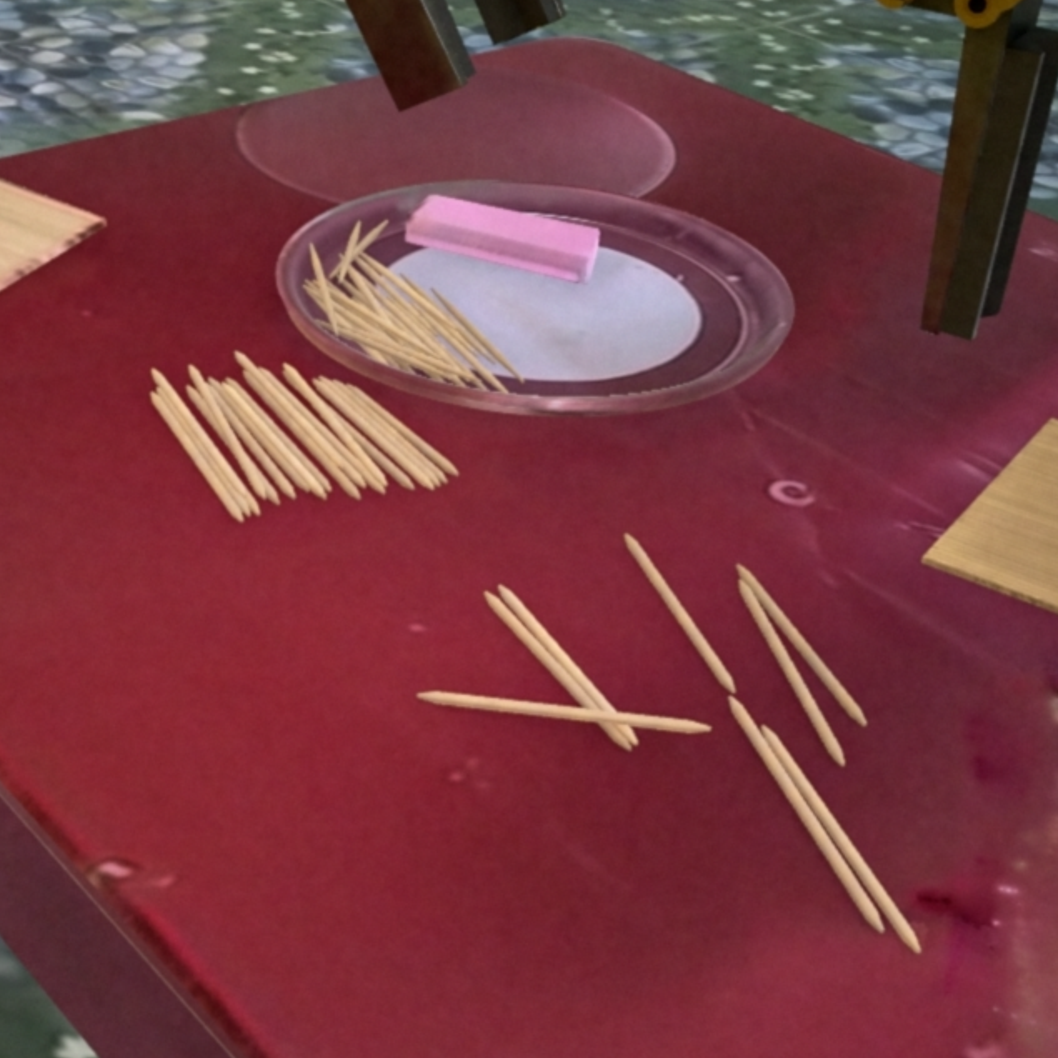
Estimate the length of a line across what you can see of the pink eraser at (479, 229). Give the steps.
True size ~ 6.0 cm
Edges: (410, 212), (594, 258)
Size in pixels = sqrt((594 - 410)**2 + (258 - 212)**2) = 190 px
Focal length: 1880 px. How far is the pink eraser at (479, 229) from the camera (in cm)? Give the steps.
Distance = focal length * true size / size in pixels = 1880 * 6.0 / 190 = 59.4 cm
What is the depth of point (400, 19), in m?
0.506
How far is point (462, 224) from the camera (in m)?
0.569
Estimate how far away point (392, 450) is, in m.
0.473
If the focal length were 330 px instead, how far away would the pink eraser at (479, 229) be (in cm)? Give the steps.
Distance = focal length * true size / size in pixels = 330 * 6.0 / 190 = 10.4 cm
